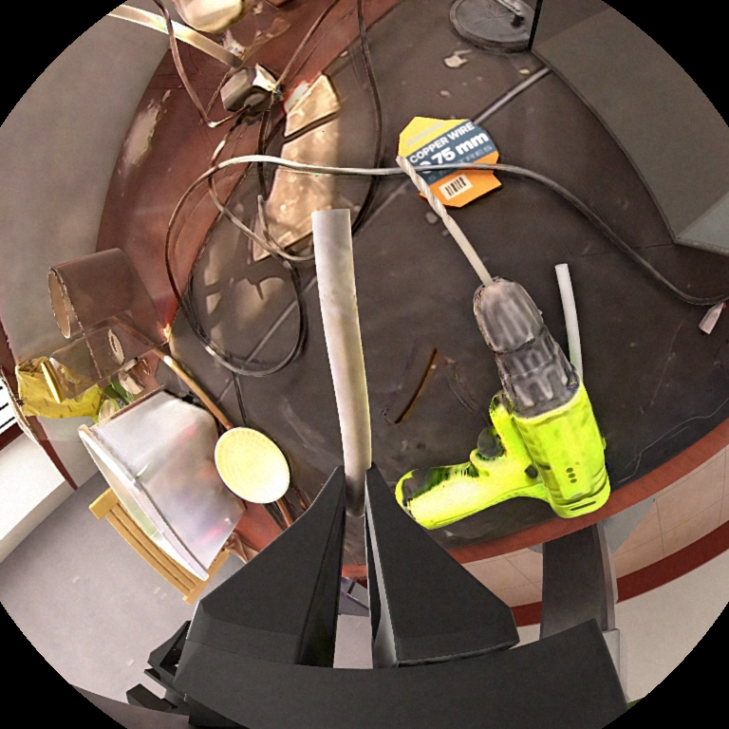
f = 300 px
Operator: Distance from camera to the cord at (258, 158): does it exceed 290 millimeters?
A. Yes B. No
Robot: B.
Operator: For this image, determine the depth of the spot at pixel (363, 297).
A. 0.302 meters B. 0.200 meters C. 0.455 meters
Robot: B.
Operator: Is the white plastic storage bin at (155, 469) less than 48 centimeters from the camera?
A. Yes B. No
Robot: A.
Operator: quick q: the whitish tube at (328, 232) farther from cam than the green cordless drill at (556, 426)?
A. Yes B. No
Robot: B.
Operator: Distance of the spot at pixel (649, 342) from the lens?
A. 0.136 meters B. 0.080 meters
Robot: A.
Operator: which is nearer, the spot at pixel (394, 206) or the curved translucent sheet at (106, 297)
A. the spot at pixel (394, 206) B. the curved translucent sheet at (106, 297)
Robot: A.
